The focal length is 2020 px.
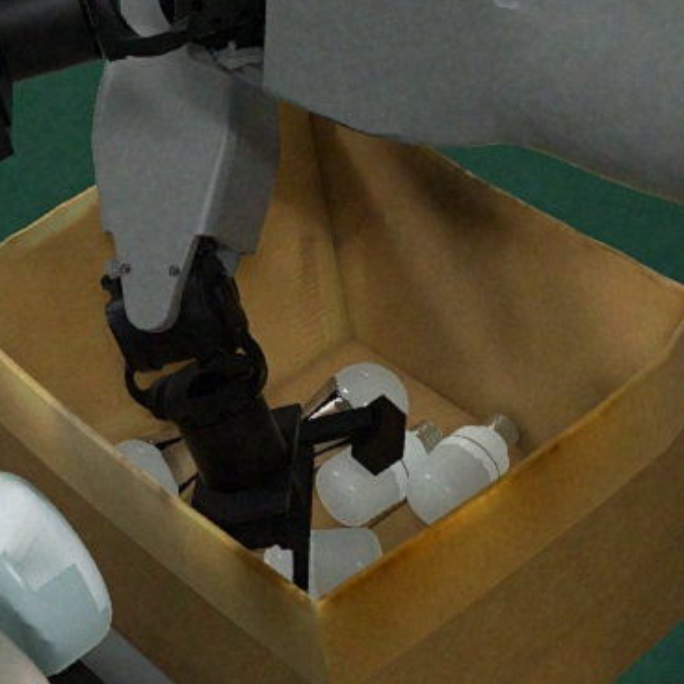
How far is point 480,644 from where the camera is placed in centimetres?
112.0

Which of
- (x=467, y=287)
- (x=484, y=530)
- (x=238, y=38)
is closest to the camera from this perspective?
(x=238, y=38)

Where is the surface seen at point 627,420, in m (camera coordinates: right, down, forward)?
(0.158, 0.044, 1.116)

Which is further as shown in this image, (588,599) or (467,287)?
(467,287)

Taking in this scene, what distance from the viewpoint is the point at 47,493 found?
124.1 centimetres

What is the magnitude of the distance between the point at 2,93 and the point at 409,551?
31.9 cm

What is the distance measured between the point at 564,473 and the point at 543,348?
0.729 feet

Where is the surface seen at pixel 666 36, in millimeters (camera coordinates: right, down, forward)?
(135, -127, 844)

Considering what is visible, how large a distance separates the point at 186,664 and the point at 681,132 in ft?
1.706

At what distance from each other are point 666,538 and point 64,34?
1.616 ft

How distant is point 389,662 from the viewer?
3.520 feet

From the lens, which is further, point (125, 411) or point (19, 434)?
point (125, 411)

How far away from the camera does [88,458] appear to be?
3.753 feet

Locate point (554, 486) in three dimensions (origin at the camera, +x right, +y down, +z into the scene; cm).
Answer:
(11.5, 7.8, 109.5)

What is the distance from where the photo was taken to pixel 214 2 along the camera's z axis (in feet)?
3.072

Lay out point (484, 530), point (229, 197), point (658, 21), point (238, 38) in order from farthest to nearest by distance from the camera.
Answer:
point (229, 197)
point (484, 530)
point (238, 38)
point (658, 21)

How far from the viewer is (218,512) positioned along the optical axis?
1.241 m

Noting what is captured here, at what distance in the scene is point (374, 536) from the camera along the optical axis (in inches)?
51.77

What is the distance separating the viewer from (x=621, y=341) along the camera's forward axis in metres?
1.233

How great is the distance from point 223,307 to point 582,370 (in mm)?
247

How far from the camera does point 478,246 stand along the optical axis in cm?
129.7

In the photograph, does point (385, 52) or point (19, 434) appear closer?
point (385, 52)
